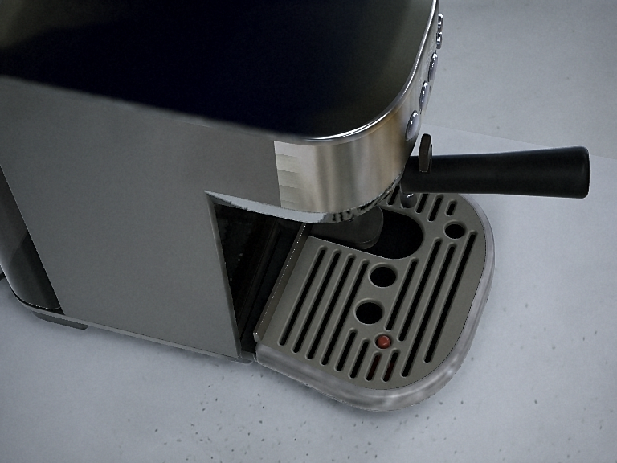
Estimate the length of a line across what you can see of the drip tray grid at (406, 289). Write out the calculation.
Real size ≈ 13.0 cm
Opposite edges: (304, 244), (466, 316)
Apparent size = √((466 − 304)² + (316 − 244)²) = 177 px
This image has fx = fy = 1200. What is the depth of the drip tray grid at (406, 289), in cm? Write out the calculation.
Distance from the camera = focal length × real size / apparent size = 1200 × 13.0 / 177 = 88.1 cm
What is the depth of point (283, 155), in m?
0.627
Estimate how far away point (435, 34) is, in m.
0.663
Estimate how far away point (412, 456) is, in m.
0.830
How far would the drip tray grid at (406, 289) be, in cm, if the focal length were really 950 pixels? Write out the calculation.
Distance from the camera = focal length × real size / apparent size = 950 × 13.0 / 177 = 69.8 cm
